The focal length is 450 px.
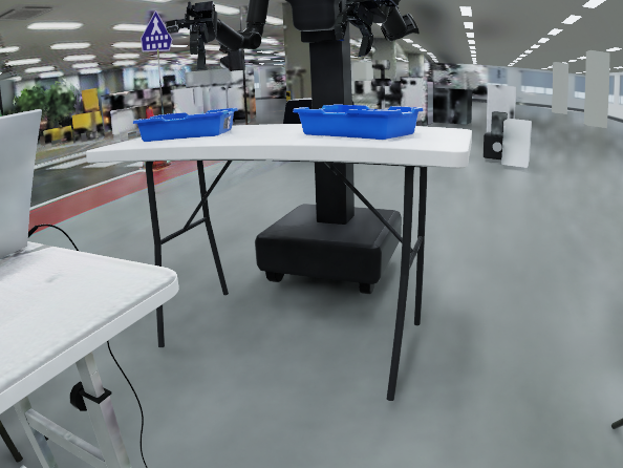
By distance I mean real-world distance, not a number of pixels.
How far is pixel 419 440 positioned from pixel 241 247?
1.739 metres

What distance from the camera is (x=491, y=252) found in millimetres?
2472

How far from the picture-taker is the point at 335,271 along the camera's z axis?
1.896 meters

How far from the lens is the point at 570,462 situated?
0.984m

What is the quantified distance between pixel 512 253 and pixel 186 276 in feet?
6.004

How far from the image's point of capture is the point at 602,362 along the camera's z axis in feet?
4.586

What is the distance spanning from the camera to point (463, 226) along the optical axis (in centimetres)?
293.8

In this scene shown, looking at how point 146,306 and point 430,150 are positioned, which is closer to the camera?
point 146,306

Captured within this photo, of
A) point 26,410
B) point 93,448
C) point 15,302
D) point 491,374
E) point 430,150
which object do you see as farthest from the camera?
point 491,374

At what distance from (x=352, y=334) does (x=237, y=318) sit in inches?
19.16

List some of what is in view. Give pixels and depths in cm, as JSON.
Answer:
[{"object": "blue bin", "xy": [352, 120], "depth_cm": 116.5}]

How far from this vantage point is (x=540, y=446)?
41.69 inches

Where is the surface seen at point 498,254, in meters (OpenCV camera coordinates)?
(1.076, 0.105, 2.439)

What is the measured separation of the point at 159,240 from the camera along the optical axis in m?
1.518

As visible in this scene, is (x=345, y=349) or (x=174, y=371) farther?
(x=345, y=349)

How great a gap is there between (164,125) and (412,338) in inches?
46.15

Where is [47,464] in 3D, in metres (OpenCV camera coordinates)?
(-0.516, 0.446, 0.695)

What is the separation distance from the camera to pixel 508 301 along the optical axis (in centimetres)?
189.6
